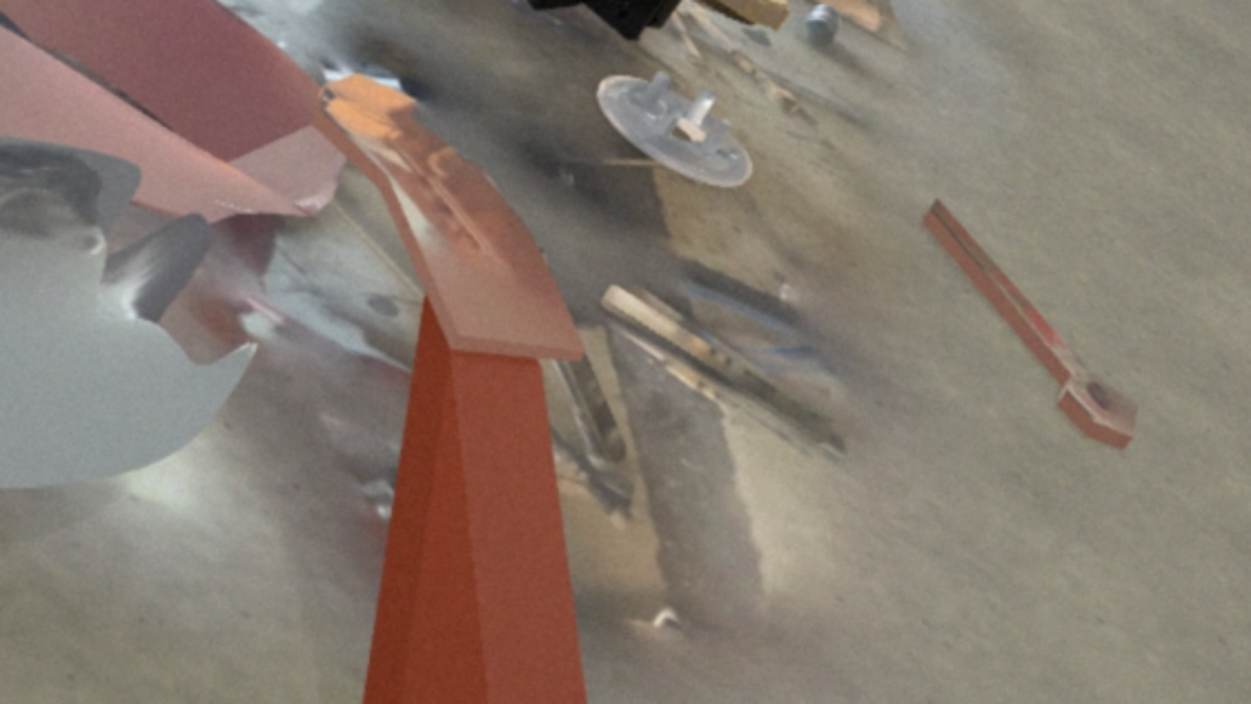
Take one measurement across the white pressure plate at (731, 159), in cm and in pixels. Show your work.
True size: about 11.9 cm
Edge pixels: (601, 84), (749, 159)
Size in the image = sqrt((749 - 601)^2 + (159 - 84)^2) = 166 px
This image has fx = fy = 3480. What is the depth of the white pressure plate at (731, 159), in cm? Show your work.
Distance = focal length * true size / size in the image = 3480 * 11.9 / 166 = 249.5 cm
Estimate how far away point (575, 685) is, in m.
1.660
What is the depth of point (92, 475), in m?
1.619
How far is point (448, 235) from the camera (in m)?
1.869
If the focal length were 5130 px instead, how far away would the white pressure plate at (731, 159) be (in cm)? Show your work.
Distance = focal length * true size / size in the image = 5130 * 11.9 / 166 = 367.8 cm
